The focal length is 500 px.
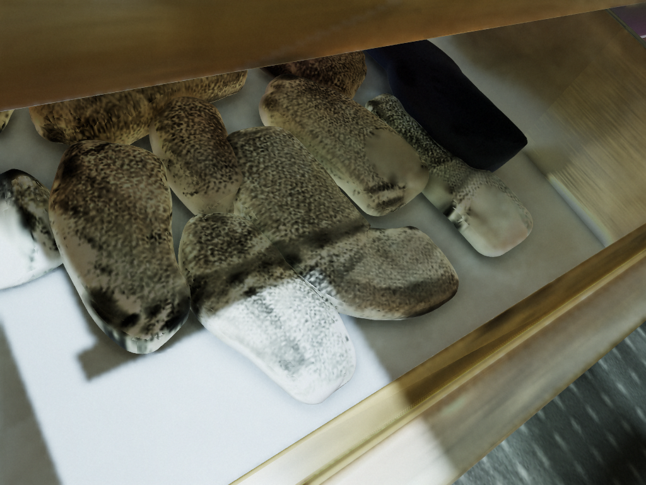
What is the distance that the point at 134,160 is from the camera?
0.338m

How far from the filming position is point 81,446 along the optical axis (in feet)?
0.901

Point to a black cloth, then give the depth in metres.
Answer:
(409, 76), 0.490 metres

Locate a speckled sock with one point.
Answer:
(375, 158)

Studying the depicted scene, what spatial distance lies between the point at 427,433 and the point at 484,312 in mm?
289

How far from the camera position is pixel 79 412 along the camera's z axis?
28.3 cm

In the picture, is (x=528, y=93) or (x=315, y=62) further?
(x=528, y=93)

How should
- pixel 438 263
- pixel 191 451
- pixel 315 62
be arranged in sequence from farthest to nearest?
1. pixel 315 62
2. pixel 438 263
3. pixel 191 451

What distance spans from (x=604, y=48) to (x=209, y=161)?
362 mm

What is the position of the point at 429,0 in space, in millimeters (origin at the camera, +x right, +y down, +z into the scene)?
(30, -68, 142)

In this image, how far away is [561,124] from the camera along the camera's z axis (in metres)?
0.502

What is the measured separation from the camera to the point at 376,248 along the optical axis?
14.75 inches

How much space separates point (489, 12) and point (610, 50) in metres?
0.357

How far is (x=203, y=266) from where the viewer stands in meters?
0.321

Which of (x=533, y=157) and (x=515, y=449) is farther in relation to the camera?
(x=533, y=157)

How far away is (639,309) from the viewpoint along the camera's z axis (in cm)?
19.6

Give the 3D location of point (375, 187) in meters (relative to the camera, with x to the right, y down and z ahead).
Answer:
(0.043, -0.045, 0.414)

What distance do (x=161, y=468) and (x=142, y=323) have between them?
0.081 m

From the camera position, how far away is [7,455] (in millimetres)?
262
